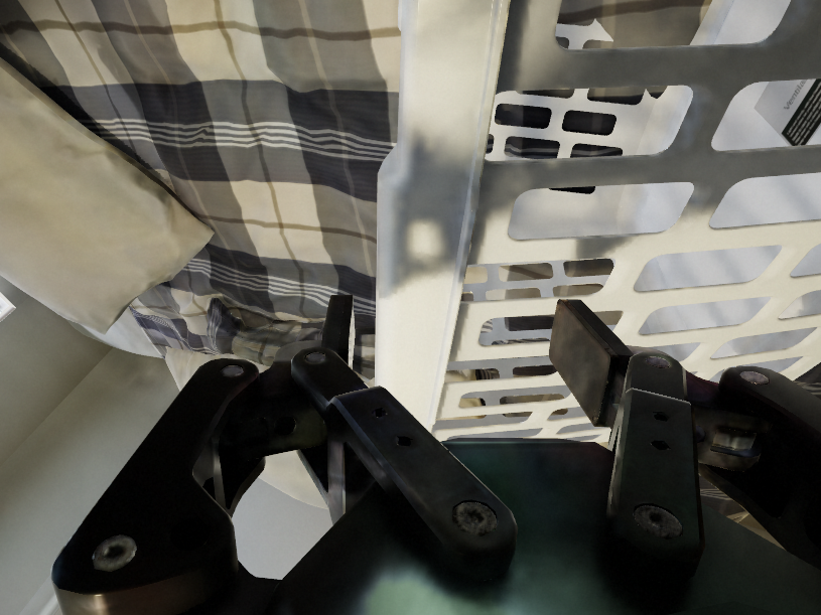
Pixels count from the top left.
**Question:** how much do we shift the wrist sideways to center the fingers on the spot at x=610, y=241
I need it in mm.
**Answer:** Right by 61 millimetres

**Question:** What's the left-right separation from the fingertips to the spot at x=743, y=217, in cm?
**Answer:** Right by 24.1 centimetres

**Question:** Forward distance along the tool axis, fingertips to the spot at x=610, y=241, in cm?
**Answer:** 2.8 centimetres

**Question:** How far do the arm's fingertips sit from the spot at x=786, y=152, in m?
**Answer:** 0.120 metres

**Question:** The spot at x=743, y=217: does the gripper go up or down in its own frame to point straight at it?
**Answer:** Down

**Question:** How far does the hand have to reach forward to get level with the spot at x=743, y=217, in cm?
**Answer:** 21.0 centimetres

